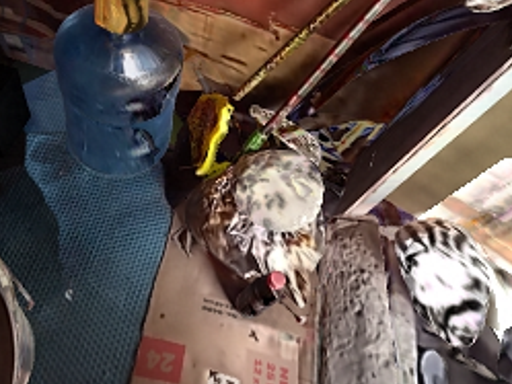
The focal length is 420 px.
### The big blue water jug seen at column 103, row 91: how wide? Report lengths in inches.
9.3

